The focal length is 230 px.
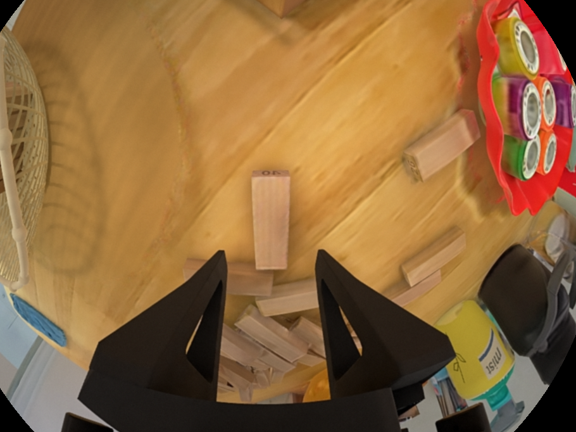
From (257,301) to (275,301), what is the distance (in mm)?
13

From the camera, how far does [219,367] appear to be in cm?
19.4

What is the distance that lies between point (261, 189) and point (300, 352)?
145 mm

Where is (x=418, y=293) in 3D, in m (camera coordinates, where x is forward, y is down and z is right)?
(0.181, 0.074, 0.124)

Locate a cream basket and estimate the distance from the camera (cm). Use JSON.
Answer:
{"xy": [34, 168], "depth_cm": 7.2}

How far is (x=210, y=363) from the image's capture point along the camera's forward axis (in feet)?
0.254

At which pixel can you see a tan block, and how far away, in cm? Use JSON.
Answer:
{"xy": [268, 196], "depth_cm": 12.6}

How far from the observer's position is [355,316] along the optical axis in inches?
2.48

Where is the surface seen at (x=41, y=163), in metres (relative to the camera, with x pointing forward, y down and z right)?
(0.082, -0.035, -0.167)

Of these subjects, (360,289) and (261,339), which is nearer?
(360,289)

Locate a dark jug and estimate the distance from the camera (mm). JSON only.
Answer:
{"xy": [513, 283], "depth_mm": 167}

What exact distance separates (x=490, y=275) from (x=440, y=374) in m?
0.156

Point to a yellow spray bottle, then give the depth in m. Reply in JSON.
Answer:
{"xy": [470, 363], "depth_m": 0.162}

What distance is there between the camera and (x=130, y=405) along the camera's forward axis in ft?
0.086

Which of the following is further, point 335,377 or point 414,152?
point 414,152

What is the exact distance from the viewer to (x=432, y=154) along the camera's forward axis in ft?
0.396

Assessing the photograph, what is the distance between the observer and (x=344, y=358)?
83 millimetres

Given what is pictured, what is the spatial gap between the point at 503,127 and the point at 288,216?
0.558 ft

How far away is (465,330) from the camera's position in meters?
0.197

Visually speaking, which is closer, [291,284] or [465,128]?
[465,128]

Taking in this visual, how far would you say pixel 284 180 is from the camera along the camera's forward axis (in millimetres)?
123
